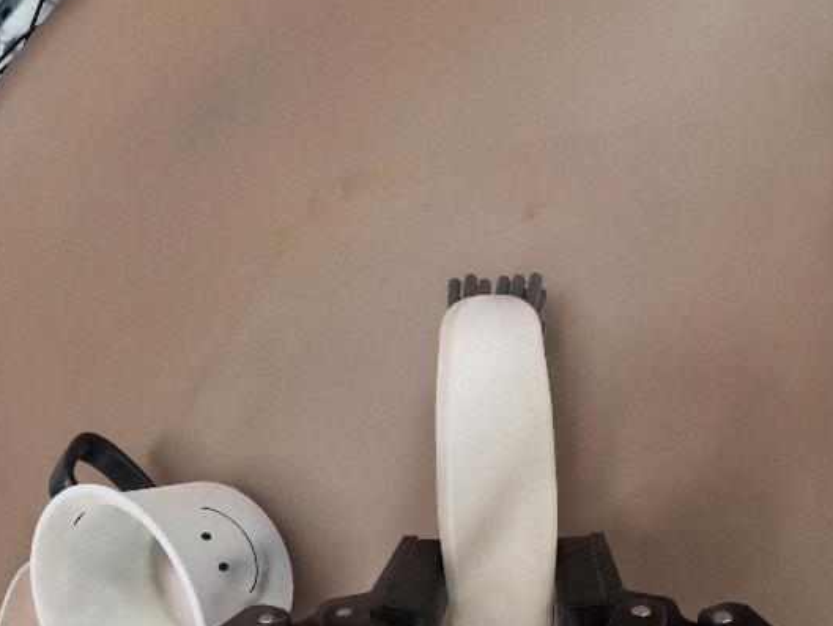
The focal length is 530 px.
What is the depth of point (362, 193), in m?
0.238
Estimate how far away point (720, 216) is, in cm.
22.7
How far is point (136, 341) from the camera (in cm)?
23.9
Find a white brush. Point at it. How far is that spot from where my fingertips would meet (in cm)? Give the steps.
Where the fingertips would meet: pixel (503, 561), depth ≈ 17.1 cm
White brush: pixel (481, 437), depth ≈ 15.3 cm
Forward = object depth − fingertip depth = 15.3 − 17.1 = -1.8 cm
Right of the fingertips ≈ -0.7 cm
Down from the fingertips ≈ -4.5 cm
Total distance = √(forward² + right² + down²) = √((-1.8)² + (-0.7)² + (-4.5)²) = 4.9 cm
